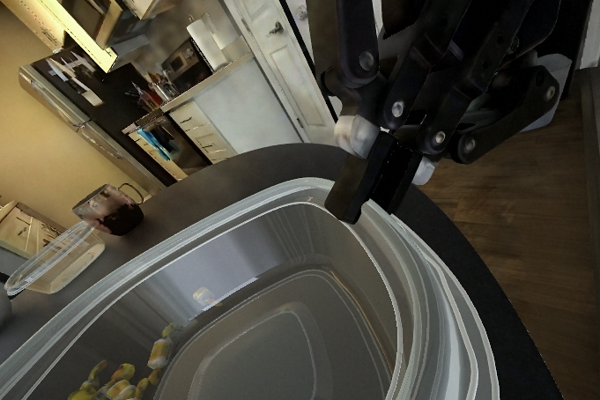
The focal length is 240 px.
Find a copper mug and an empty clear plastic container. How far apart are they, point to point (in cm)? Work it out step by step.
Copper mug: at (107, 208), depth ≈ 51.3 cm
Empty clear plastic container: at (49, 262), depth ≈ 46.2 cm
Offset in the image plane ≈ 12.2 cm
Depth offset = 51.3 - 46.2 = 5.1 cm
Distance = sqrt(offset in the image plane^2 + depth offset^2) = sqrt(12.2^2 + 5.1^2) = 13.2 cm
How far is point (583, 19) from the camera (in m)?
1.07
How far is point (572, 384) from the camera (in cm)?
60.4
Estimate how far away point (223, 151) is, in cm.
184.1
